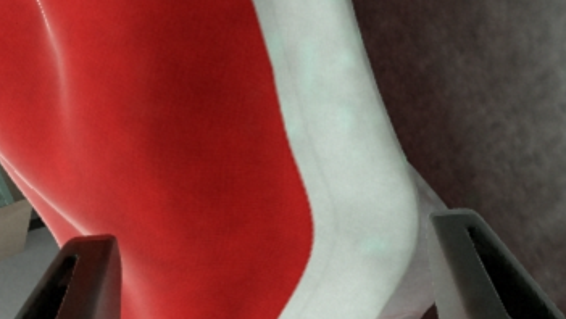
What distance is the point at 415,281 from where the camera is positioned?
152mm

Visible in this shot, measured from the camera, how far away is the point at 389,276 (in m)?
0.122

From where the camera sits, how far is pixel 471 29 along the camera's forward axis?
0.455 feet

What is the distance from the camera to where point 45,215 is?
170 mm

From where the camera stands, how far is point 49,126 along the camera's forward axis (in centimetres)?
12.3

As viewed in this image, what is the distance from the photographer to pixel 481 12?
13.5 centimetres

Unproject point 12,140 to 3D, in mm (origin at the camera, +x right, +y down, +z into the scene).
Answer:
(-43, -3, 129)

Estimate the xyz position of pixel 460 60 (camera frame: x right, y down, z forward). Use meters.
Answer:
(0.032, -0.018, 0.144)

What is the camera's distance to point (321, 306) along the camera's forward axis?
5.09 inches

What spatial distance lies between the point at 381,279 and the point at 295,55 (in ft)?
0.125

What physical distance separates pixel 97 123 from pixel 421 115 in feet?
0.235

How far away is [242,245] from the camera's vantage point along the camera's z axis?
126 millimetres

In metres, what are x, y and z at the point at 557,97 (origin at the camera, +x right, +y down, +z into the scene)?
(0.044, -0.010, 0.127)

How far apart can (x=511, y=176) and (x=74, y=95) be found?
3.04 inches

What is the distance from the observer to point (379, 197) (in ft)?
0.377
